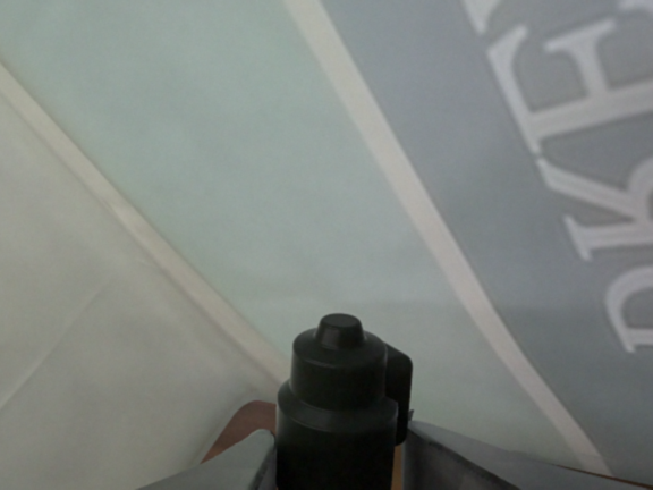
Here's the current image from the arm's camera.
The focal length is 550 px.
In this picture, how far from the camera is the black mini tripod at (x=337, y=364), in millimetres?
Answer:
I'd estimate 77 millimeters.
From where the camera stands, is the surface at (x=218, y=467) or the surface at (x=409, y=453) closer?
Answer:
The surface at (x=218, y=467) is closer to the camera.
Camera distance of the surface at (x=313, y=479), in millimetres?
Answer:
It's roughly 80 millimeters from the lens.
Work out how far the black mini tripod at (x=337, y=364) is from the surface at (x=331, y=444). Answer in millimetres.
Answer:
roughly 11 millimeters
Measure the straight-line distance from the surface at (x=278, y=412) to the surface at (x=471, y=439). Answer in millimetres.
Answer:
Looks like 29 millimeters.
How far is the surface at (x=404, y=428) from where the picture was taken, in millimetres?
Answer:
The camera is 88 millimeters from the surface at (x=404, y=428).
